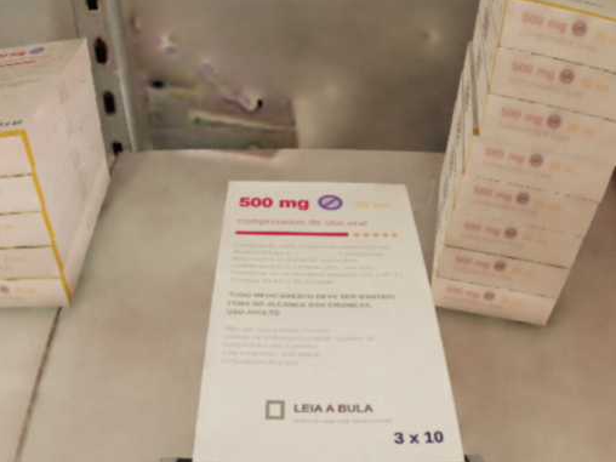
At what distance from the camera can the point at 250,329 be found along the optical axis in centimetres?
16.9

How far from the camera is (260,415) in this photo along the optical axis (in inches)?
5.76

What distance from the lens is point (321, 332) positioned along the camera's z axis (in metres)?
0.169

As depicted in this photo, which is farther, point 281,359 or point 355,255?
point 355,255

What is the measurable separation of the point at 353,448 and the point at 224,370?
42 millimetres

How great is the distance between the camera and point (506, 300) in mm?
308

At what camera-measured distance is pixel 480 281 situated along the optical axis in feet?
1.001

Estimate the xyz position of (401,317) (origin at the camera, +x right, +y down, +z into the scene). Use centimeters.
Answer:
(2.9, 2.6, 17.5)

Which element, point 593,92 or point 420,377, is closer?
point 420,377

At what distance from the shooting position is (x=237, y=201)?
0.710 feet

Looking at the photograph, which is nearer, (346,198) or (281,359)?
(281,359)

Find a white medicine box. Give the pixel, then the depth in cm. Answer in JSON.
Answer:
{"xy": [528, 246], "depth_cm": 28.5}

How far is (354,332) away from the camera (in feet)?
0.557

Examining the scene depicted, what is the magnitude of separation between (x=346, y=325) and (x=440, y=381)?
0.033 metres

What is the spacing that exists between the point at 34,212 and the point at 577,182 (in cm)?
26.8

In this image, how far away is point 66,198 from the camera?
1.031 feet

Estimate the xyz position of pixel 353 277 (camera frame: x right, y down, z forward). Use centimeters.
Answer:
(1.5, 1.5, 18.8)

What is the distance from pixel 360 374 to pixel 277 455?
0.035 meters
